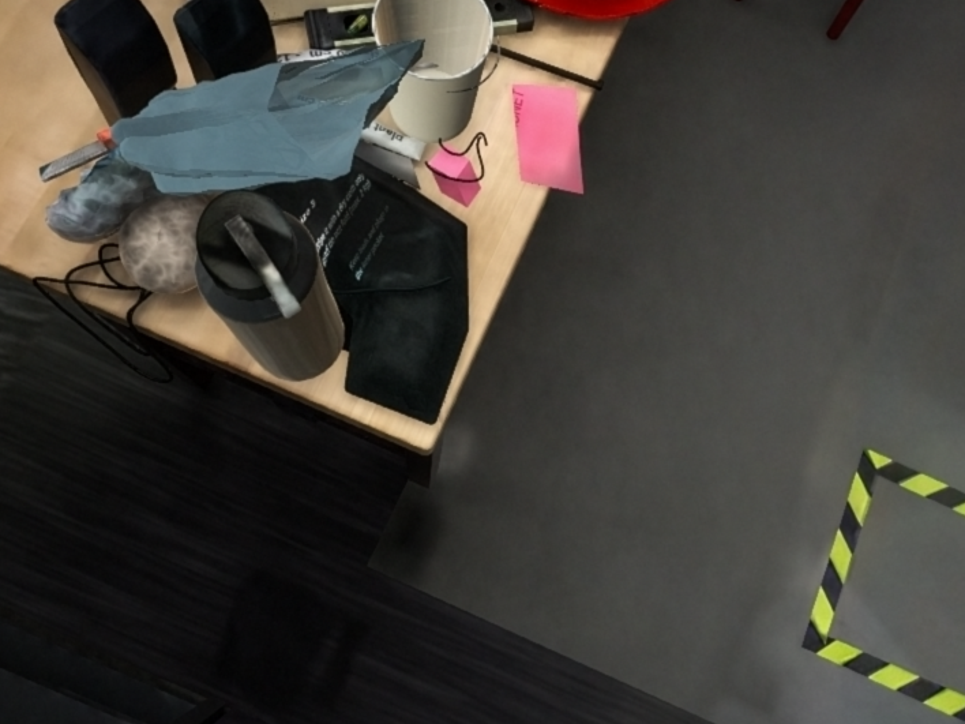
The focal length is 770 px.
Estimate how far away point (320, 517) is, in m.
1.617
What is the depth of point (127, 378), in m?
1.618
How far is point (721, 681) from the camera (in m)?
1.665
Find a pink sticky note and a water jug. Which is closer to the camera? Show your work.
Pink sticky note: pixel (551, 139), depth ≈ 74.8 cm
Water jug: pixel (303, 345), depth ≈ 58.8 cm
Comparison: 58.8 < 74.8
Closer: water jug
